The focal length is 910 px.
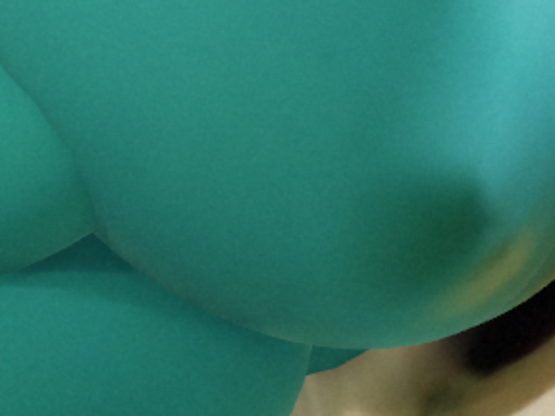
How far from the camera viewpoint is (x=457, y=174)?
1.322 ft

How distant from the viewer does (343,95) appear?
1.176ft

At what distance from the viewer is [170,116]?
35.5 cm

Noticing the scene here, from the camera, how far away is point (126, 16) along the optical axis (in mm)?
339

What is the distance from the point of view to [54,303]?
0.458 metres

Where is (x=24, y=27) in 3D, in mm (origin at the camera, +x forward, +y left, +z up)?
(357, 95, 67)

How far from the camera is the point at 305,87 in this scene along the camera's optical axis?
0.353m

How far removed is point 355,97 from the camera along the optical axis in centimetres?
36.0

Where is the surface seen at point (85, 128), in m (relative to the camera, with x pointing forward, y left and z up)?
(0.371, 0.075, 0.031)

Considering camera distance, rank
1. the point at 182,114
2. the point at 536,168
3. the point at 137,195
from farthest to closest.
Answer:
the point at 536,168
the point at 137,195
the point at 182,114

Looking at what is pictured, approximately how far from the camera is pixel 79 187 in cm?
40.1

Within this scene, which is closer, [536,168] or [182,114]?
[182,114]

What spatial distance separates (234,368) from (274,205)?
187 mm

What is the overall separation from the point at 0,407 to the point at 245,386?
15.0 cm

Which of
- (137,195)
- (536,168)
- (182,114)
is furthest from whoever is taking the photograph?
(536,168)

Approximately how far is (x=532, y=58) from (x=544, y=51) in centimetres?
1.2

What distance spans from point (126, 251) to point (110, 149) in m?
0.084

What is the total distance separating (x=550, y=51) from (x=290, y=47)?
14.9 centimetres

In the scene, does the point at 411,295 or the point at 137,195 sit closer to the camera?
the point at 137,195

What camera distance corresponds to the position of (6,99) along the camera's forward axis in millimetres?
381

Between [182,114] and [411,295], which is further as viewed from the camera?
[411,295]

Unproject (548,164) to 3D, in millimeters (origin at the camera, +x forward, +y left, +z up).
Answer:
(450, -135, 22)

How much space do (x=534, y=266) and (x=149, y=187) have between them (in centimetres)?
24.5
